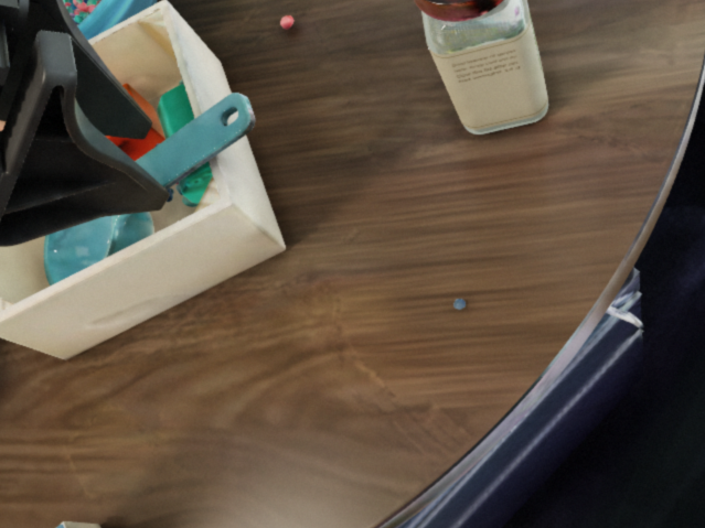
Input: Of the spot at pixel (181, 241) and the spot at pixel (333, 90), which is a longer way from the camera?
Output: spot at pixel (333, 90)
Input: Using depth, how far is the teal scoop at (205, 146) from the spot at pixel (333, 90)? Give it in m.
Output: 0.099
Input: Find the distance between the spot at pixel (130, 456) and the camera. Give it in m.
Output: 0.402
